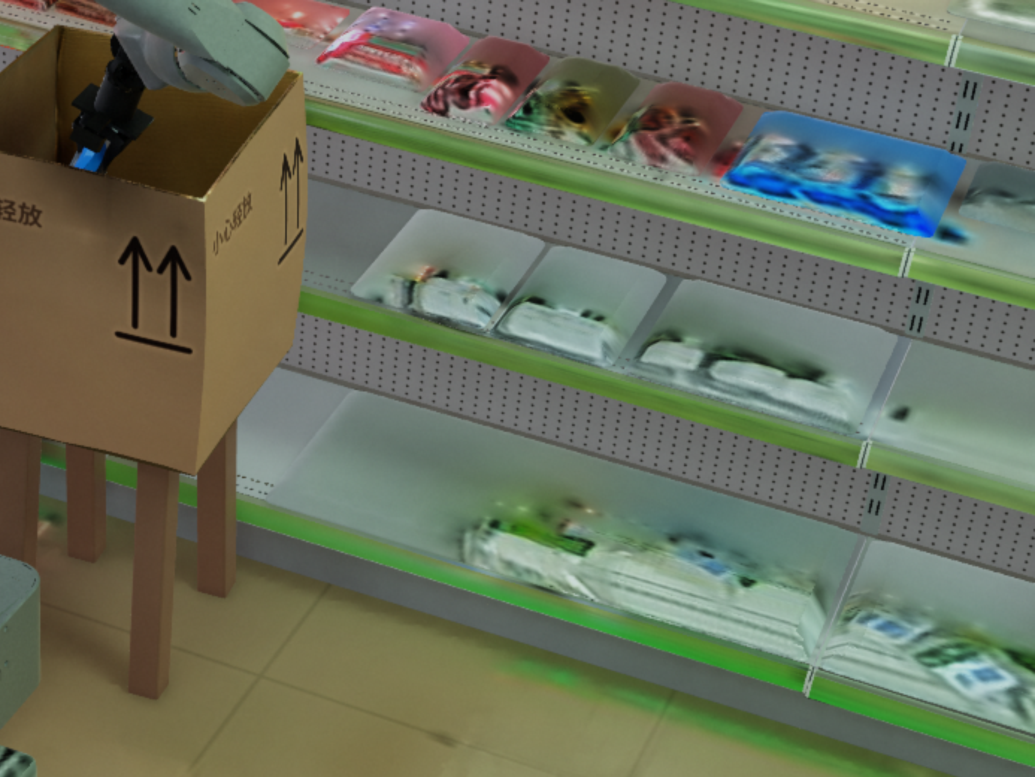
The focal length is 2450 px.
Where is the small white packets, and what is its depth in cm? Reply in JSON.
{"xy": [766, 607], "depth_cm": 378.1}
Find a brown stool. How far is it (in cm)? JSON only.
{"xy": [151, 590], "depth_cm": 366.6}
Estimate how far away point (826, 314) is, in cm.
379.2
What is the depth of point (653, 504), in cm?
398.4
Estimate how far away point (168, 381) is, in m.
3.37
